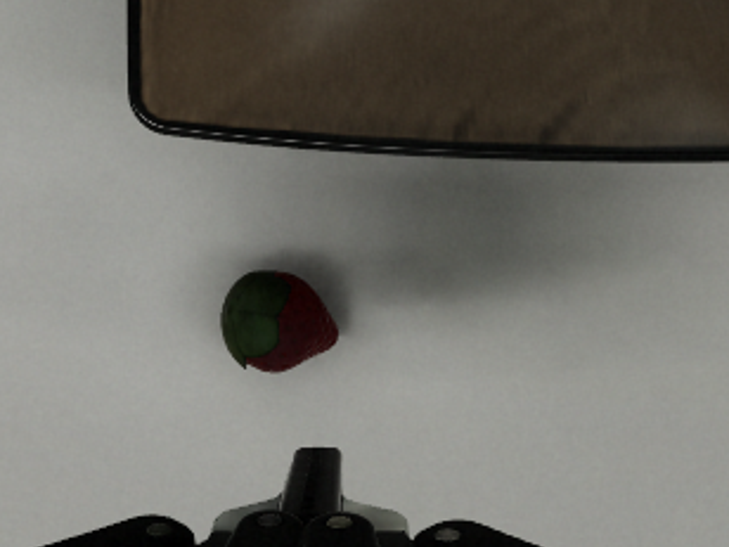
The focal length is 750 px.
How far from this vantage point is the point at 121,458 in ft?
0.87

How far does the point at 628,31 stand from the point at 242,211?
0.434 ft

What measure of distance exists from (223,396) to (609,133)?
0.515 ft

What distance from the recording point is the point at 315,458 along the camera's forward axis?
6.29 inches

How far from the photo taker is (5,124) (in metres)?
0.23

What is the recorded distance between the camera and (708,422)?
0.27 meters

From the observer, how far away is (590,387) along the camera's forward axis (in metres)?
0.26

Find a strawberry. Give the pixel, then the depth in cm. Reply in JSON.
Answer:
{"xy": [273, 323], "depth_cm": 21.9}

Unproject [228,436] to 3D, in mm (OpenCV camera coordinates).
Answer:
(-48, 59, 263)

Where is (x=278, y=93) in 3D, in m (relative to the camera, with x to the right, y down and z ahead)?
(-0.021, -0.043, 0.177)

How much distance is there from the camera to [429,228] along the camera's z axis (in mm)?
244

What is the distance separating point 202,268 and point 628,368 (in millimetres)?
153

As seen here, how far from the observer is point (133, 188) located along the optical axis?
0.786ft

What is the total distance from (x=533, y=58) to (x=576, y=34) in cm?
1.5

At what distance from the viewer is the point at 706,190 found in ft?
0.79
